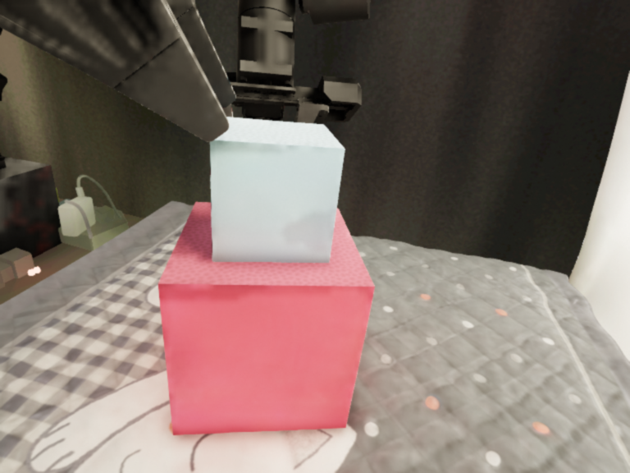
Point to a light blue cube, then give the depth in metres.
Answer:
(291,202), 0.179 metres

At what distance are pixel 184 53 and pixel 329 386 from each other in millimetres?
172

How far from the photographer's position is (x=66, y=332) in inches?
10.84

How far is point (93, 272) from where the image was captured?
34.7cm

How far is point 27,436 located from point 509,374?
30.8 cm

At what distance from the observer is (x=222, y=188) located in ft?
0.562

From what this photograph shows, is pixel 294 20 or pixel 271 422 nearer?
pixel 271 422

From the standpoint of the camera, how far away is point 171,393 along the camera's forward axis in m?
0.196

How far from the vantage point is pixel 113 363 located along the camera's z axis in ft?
0.828

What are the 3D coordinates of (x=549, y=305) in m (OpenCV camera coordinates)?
(0.230, 0.068, 0.373)

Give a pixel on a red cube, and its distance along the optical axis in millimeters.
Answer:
[285,332], 187 millimeters

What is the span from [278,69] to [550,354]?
34.1 cm

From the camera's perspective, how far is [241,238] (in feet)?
0.603

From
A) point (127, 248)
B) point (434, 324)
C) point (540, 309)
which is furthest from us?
point (127, 248)

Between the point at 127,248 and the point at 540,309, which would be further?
the point at 127,248

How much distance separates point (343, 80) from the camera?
0.367m

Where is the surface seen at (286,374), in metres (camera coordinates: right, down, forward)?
(-0.015, 0.073, 0.200)

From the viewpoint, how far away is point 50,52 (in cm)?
11.2

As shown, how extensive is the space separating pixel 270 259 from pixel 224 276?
0.083 ft
